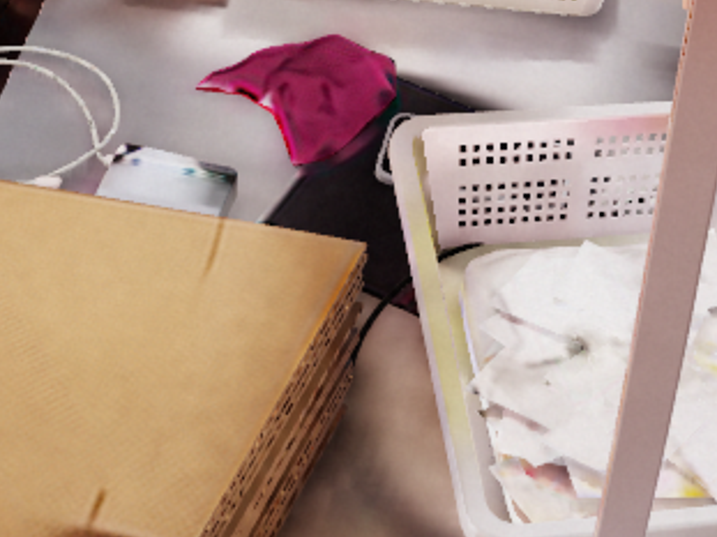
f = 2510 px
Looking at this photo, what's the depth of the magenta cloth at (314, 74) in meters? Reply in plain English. The magenta cloth at (314, 74) sits about 2.08 m away.
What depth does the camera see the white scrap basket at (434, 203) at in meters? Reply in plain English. Close to 1.93 m.
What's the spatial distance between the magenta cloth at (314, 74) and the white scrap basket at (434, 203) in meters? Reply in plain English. About 0.21 m apart.
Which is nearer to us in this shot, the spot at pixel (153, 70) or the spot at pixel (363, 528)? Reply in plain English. The closer one is the spot at pixel (363, 528).
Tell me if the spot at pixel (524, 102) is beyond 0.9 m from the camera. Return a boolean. true
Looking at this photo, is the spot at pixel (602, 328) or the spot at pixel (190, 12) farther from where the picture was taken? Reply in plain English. The spot at pixel (190, 12), by depth.
